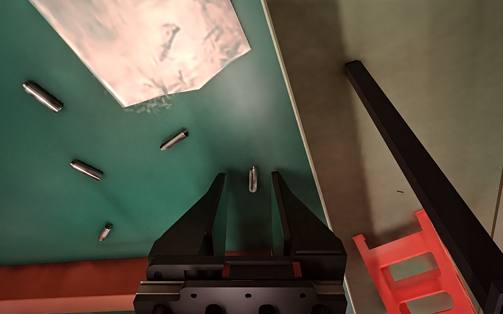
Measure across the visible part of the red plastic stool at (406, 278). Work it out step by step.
True span ≈ 33.3 cm
Edge pixels: (378, 292), (451, 258)
Span in pixels = √((451 - 378)² + (292 - 258)²) = 81 px
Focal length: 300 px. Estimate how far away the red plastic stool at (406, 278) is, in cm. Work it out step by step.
Distance = focal length · true span / span in pixels = 300 · 33.3 / 81 = 123.3 cm
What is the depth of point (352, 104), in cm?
99.0
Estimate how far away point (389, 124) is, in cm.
62.0
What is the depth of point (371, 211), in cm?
131.4
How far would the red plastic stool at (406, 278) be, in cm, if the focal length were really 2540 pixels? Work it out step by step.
Distance = focal length · true span / span in pixels = 2540 · 33.3 / 81 = 1044.2 cm
